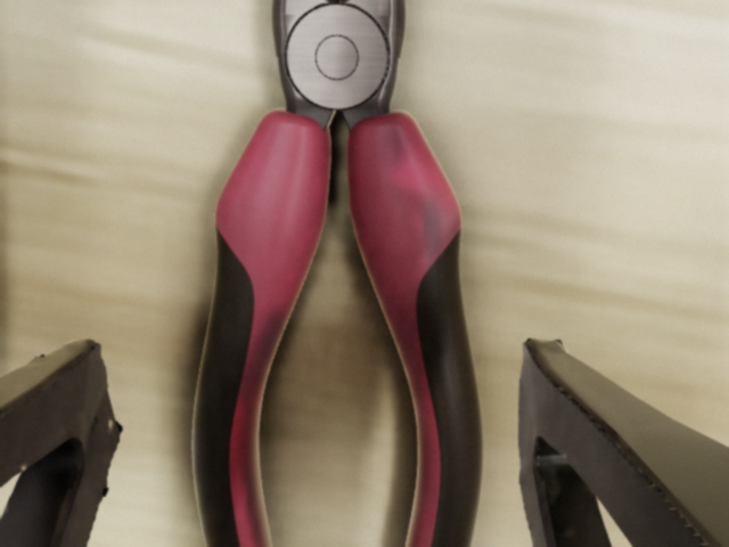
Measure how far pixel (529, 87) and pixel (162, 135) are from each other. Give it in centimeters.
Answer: 6.8 cm
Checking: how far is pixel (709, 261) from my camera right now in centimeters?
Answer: 14.5 cm
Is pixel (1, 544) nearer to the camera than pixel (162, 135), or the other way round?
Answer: Pixel (1, 544)
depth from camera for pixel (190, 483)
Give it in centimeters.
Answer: 16.4 cm
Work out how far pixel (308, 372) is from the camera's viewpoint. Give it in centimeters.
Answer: 15.6 cm
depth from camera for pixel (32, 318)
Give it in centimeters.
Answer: 15.6 cm
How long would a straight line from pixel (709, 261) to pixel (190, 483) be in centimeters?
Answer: 11.4 cm
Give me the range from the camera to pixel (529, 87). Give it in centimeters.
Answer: 13.9 cm
